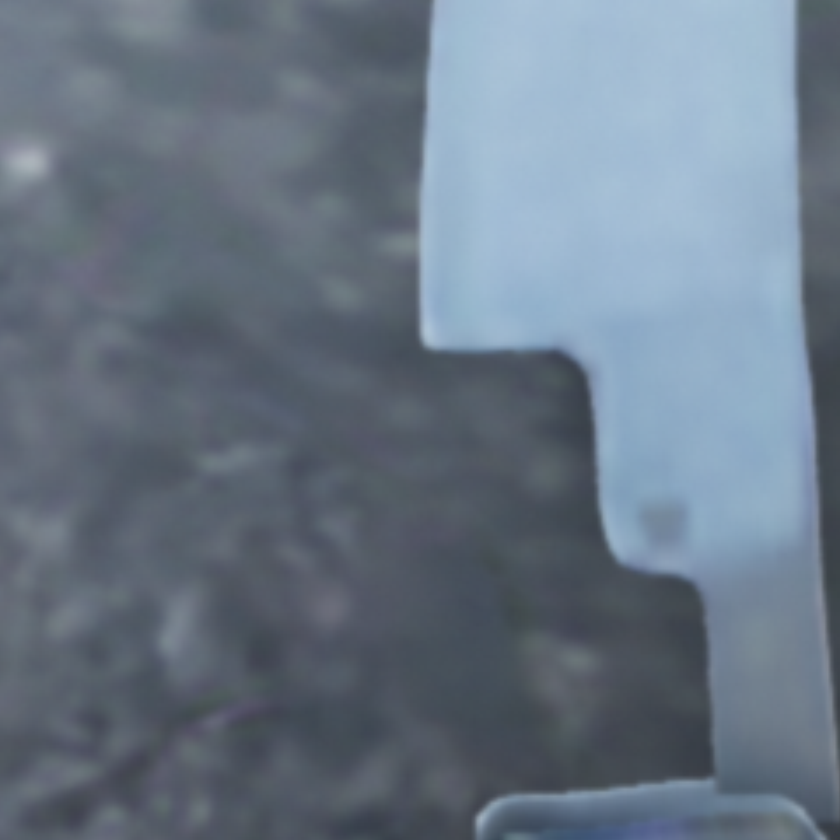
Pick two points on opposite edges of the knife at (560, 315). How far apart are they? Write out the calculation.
Physical span: about 3.2 cm
Endpoints: (420, 321), (801, 305)
Span in pixels = sqrt((801 - 420)^2 + (321 - 305)^2) = 381 px
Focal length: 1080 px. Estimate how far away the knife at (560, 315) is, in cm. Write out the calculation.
Depth = focal length * physical span / span in pixels = 1080 * 3.2 / 381 = 9.1 cm
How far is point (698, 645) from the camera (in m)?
0.14
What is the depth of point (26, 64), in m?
0.15
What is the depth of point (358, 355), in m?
0.14
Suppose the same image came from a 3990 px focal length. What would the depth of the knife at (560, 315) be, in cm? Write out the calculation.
Depth = focal length * physical span / span in pixels = 3990 * 3.2 / 381 = 33.5 cm
